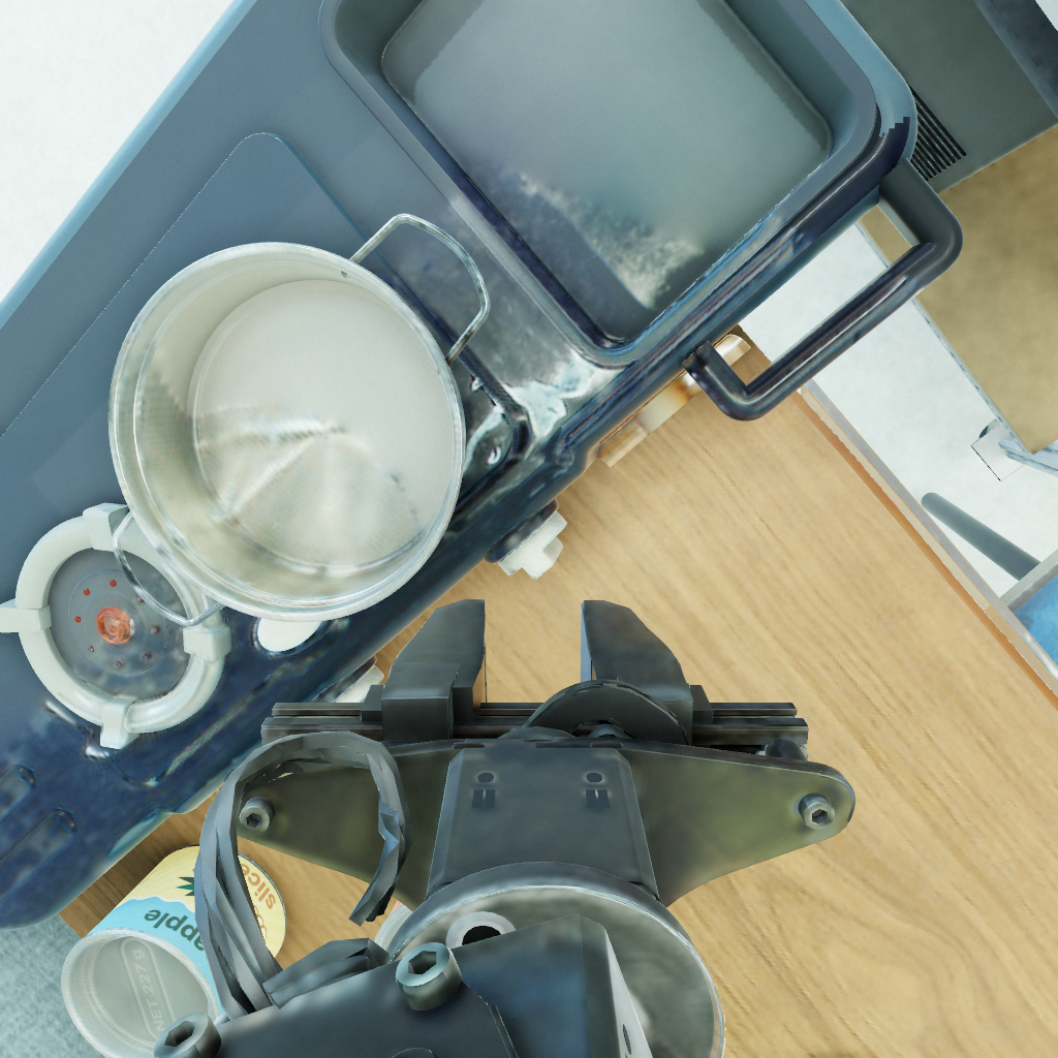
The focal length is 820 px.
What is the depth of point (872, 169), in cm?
21.6
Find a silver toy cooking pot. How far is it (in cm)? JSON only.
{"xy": [354, 410], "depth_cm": 24.3}
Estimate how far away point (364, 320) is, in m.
0.237
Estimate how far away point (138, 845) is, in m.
0.372
